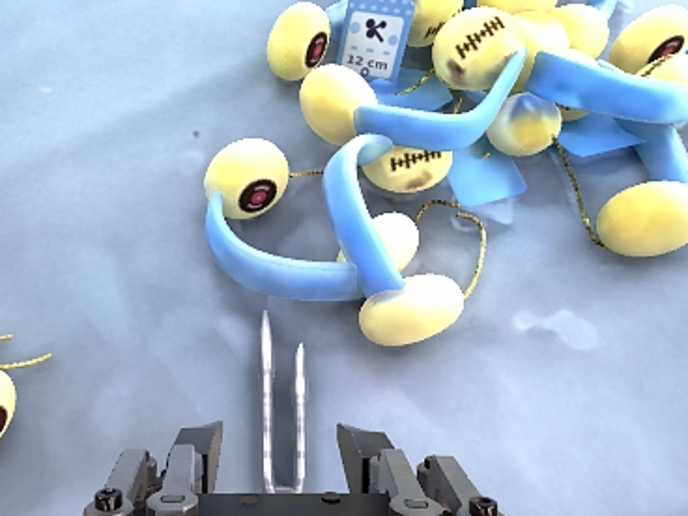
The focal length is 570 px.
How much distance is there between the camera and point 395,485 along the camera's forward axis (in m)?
0.134

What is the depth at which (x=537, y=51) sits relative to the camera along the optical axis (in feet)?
1.099

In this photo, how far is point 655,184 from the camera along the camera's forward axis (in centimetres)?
30.1

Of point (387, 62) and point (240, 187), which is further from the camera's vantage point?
point (387, 62)

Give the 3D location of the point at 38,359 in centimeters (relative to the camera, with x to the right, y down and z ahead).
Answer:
(-14.0, 4.7, 24.4)

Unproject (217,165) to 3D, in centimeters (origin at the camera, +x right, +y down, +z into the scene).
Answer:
(-6.3, -4.5, 27.8)

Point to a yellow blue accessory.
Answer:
[260,176]

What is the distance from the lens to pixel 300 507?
5.18 inches

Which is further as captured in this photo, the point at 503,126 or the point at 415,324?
the point at 503,126

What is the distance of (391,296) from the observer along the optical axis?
0.249 meters

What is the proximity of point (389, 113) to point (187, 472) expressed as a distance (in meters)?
0.199

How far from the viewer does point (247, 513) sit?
12.7cm

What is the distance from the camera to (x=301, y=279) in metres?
0.254

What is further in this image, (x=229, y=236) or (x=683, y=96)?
(x=683, y=96)

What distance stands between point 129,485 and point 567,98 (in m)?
0.292

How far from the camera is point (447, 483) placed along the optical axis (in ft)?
0.453

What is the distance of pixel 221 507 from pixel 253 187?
0.593 ft

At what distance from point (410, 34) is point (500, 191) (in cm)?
11.0
